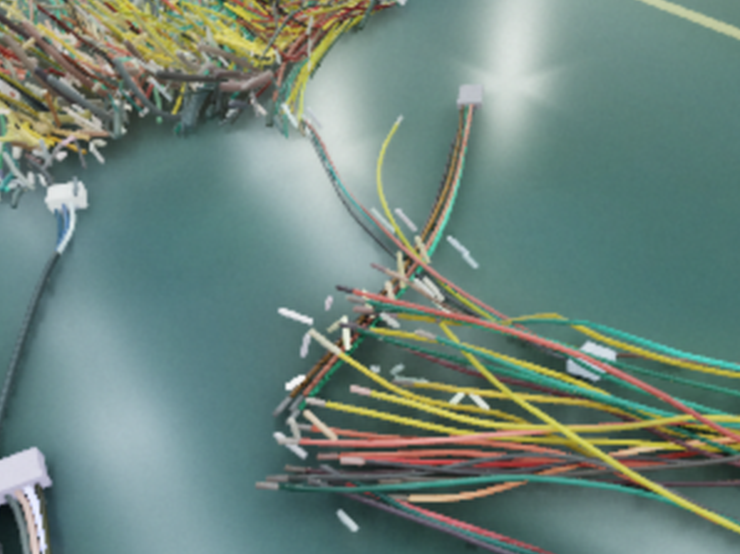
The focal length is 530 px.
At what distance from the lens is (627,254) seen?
190 millimetres

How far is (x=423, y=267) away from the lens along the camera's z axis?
7.18 inches

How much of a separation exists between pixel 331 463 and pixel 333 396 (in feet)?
0.072

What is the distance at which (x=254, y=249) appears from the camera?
0.203m

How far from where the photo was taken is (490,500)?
0.402ft

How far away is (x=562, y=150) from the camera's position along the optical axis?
0.244 metres

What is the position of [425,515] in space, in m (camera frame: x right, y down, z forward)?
(0.013, 0.056, 0.112)

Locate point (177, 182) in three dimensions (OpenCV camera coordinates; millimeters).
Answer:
(-78, -33, 239)

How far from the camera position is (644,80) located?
290mm

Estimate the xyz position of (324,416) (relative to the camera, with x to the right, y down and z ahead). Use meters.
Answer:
(-0.012, 0.042, 0.146)

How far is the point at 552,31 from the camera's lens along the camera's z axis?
0.341m

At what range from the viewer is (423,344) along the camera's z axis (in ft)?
0.538

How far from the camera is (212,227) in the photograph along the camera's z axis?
0.215 meters
